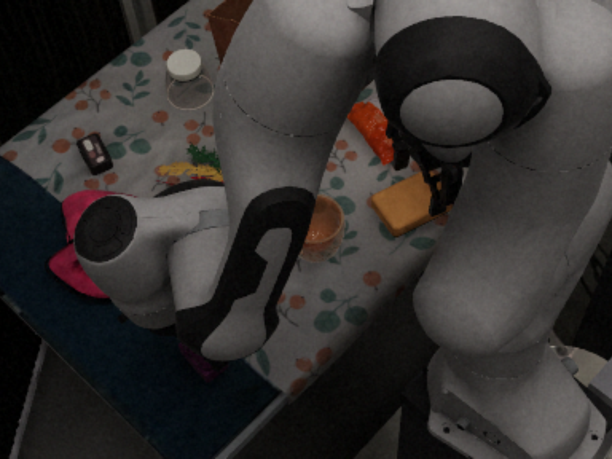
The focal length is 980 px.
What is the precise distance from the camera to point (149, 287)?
97.6 centimetres

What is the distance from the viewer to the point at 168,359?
1.290m

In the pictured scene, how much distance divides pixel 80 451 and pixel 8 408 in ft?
0.585

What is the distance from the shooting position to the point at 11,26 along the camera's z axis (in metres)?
1.595

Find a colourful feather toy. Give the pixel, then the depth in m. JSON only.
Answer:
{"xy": [209, 155], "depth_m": 1.429}

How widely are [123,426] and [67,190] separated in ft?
2.388

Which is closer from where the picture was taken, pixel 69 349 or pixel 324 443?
pixel 69 349

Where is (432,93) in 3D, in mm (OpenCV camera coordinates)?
(81, -87, 626)

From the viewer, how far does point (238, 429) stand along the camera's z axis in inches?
48.56

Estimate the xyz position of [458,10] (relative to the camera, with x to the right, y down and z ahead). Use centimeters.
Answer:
(9.7, -14.0, 62.7)

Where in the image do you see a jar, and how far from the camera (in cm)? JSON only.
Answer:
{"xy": [200, 93], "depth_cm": 149.1}

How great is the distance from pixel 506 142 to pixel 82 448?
4.792 ft

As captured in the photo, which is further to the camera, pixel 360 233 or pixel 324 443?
pixel 324 443

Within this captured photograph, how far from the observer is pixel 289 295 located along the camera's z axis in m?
1.333

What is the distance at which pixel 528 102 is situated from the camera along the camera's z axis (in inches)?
25.61

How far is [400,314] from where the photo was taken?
2.116m

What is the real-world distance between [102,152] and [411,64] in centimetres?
90.9

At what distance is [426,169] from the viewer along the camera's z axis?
1.267 metres
